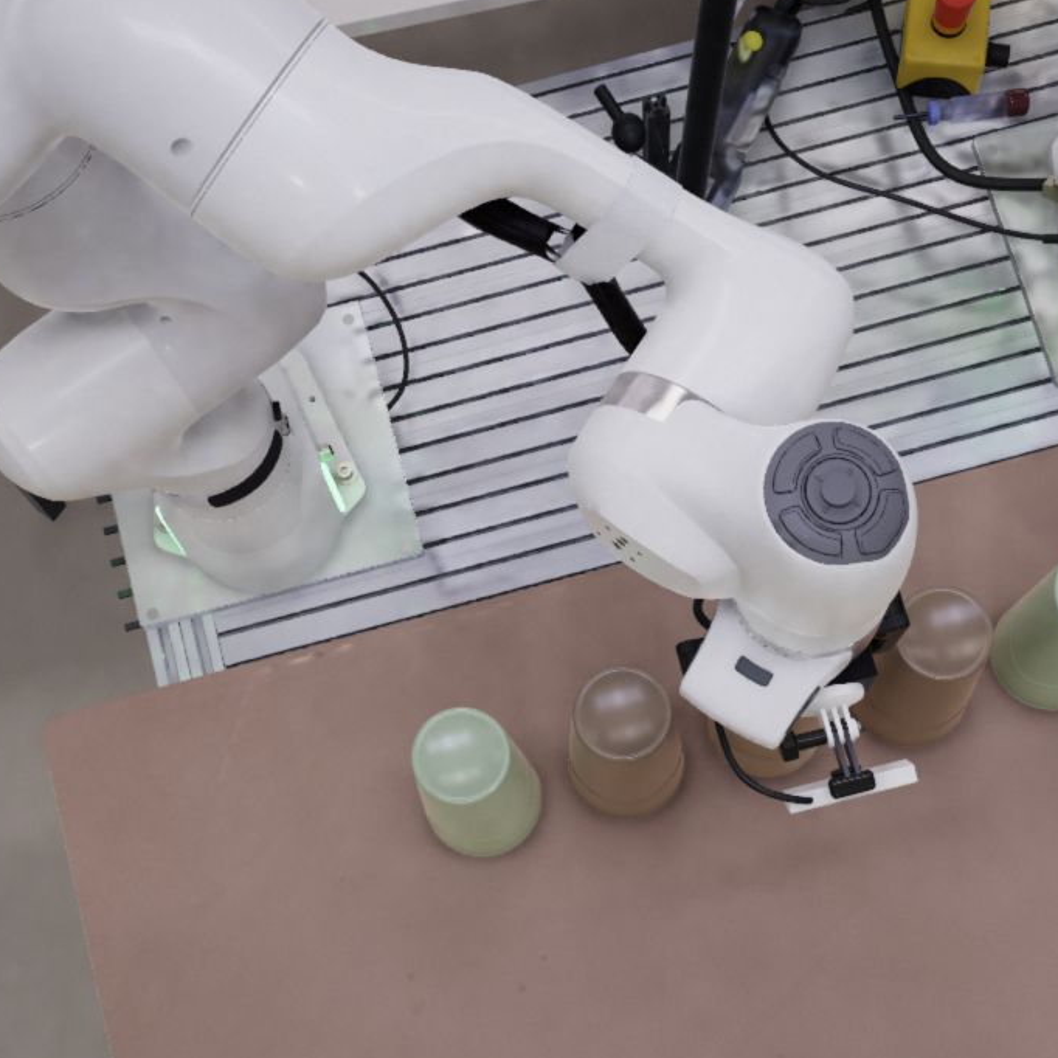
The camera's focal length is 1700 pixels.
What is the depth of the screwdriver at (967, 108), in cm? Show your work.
Physical span ≈ 11.8 cm
Opposite edges: (896, 119), (1030, 100)
Span in the image = sqrt((1030 - 896)^2 + (119 - 100)^2) = 135 px
Depth = focal length * physical span / span in the image = 1700 * 11.8 / 135 = 148.6 cm
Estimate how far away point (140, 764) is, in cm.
130.1
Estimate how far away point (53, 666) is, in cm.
225.3
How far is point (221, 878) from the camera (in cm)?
128.1
